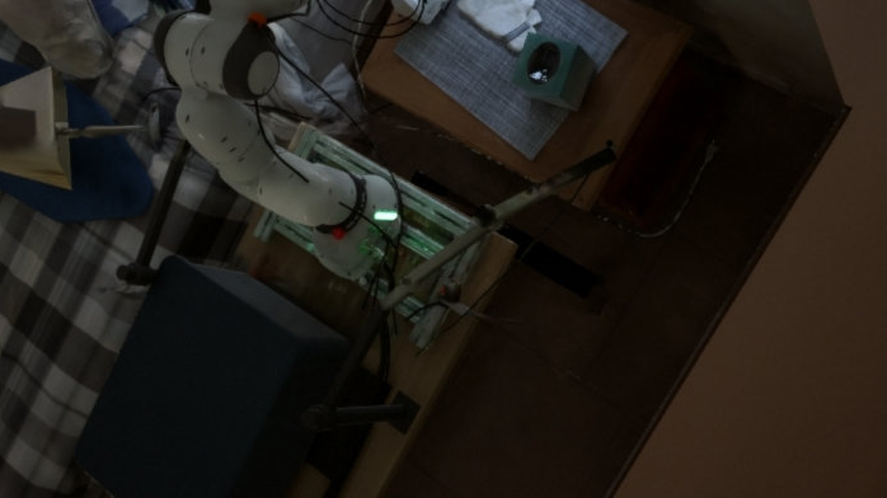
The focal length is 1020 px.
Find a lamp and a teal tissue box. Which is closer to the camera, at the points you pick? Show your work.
Lamp: at (27, 116), depth ≈ 231.6 cm
Teal tissue box: at (557, 69), depth ≈ 201.8 cm
Compare the depths: 201.8 < 231.6
Answer: teal tissue box
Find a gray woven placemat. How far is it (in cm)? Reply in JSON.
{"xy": [456, 45], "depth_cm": 227.4}
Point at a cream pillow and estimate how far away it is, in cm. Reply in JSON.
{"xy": [76, 47], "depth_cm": 262.2}
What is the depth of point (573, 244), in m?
2.726
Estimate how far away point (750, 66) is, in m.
2.526
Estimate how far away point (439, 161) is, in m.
2.949
